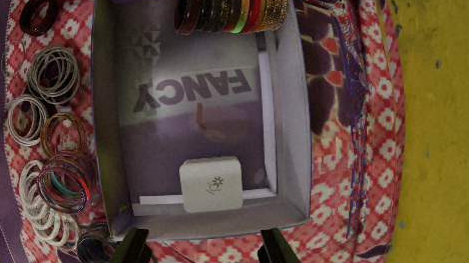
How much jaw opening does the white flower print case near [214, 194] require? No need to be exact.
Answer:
The white flower print case near [214, 194]: about 6 cm.
